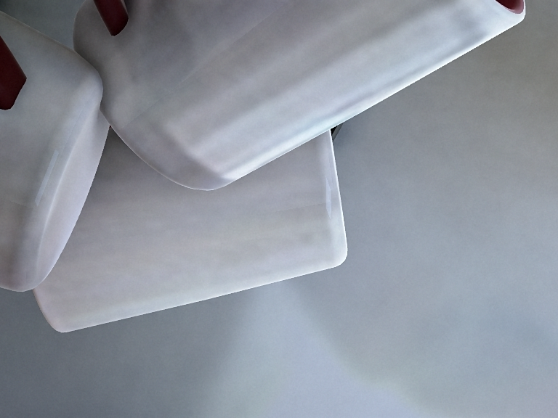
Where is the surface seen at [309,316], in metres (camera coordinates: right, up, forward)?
(0.014, -0.051, 0.590)

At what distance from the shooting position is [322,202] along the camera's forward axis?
1.438 feet

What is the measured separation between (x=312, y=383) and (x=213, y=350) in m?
0.049

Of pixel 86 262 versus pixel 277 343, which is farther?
pixel 277 343

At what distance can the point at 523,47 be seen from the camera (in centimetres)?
60.9

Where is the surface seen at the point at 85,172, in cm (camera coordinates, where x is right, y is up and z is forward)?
(-5.6, 1.1, 36.3)

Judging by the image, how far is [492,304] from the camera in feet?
1.921

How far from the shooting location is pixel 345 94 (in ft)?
1.096

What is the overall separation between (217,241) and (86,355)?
179 mm

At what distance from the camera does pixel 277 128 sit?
0.341m

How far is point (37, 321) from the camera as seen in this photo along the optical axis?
0.598 meters

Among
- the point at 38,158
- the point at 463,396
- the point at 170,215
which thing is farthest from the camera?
the point at 463,396

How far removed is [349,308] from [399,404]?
0.050m

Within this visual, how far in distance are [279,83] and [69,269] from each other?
144mm

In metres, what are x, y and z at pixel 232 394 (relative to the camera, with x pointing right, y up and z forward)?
(-0.022, -0.087, 0.585)

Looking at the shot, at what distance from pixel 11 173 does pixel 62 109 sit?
0.84 inches

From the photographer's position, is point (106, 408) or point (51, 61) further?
point (106, 408)

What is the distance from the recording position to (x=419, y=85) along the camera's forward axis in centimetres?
60.9

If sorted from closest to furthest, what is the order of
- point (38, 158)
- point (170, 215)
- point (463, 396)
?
1. point (38, 158)
2. point (170, 215)
3. point (463, 396)

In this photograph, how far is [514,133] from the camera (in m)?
0.601

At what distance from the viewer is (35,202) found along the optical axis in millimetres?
322

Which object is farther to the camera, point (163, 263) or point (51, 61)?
point (163, 263)

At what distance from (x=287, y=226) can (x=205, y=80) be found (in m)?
0.120
